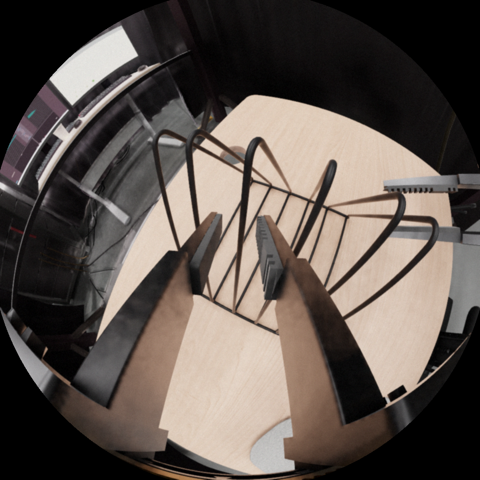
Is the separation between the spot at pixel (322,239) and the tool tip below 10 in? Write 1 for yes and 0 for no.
1
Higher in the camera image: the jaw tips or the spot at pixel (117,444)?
the jaw tips
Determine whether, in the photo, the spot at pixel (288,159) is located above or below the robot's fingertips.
above
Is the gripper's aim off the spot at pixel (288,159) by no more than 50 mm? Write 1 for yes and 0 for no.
0
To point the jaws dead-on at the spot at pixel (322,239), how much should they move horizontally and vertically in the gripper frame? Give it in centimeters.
right: 11.1 cm; down: 5.7 cm
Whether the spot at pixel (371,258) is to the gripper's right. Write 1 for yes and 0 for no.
1
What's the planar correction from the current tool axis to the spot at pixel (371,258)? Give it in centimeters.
right: 18.9 cm; down: 7.4 cm
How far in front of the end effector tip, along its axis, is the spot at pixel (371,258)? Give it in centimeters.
about 8.2 cm
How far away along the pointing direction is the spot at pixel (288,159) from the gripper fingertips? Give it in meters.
about 0.210 m
